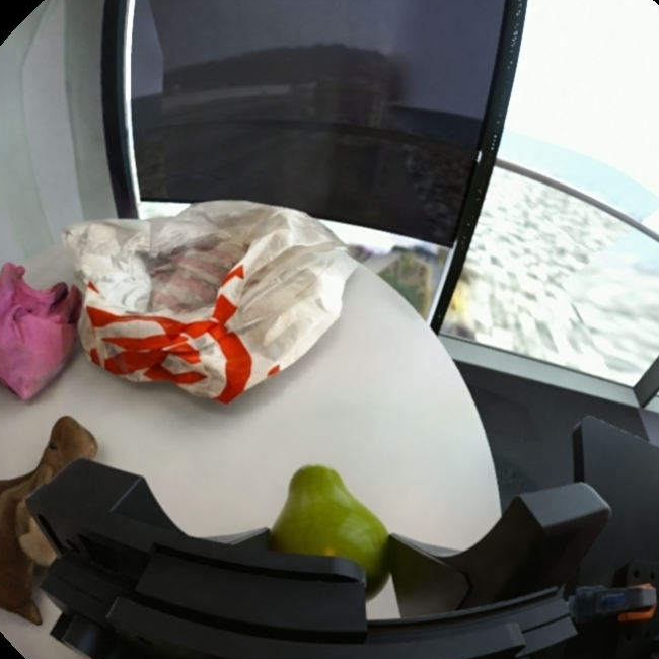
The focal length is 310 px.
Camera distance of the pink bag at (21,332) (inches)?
8.3 inches.
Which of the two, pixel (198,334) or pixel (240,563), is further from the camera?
Pixel (198,334).
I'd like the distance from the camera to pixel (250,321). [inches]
11.8 inches.
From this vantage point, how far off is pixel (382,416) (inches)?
11.0 inches.
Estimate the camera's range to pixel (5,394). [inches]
9.3 inches.
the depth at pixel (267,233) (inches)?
11.8 inches.
